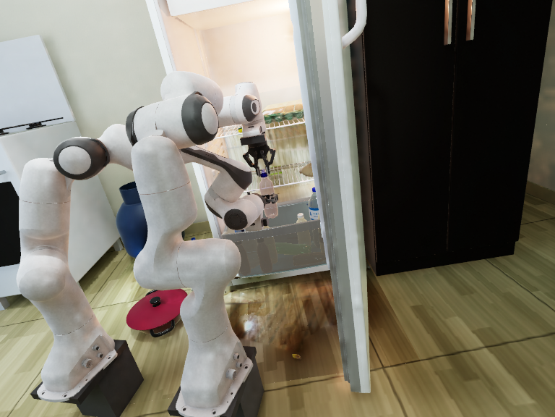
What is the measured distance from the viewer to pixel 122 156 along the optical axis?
2.733 ft

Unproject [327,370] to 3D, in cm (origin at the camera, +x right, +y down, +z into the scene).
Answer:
(16.2, 52.9, 101.9)

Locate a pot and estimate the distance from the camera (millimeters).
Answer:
(168, 326), 1303 millimeters

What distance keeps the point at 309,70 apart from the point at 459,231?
1.076 metres

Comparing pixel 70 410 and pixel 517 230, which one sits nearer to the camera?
pixel 70 410

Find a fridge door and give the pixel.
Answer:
(335, 100)

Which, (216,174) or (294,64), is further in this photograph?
(294,64)

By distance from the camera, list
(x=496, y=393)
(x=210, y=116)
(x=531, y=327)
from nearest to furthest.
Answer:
(x=210, y=116), (x=496, y=393), (x=531, y=327)

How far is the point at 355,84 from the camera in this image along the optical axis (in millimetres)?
1215

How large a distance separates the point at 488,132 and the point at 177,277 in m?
1.193

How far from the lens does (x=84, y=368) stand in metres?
0.898

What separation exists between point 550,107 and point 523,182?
2.494 feet

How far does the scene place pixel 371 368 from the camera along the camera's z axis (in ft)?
3.267

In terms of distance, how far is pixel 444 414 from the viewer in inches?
32.88

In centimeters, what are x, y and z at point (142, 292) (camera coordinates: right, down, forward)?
(-71.0, 43.7, 163.0)

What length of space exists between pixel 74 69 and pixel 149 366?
1.682 meters

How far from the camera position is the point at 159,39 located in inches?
42.68

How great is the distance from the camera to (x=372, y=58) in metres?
1.053

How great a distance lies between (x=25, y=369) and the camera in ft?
4.131
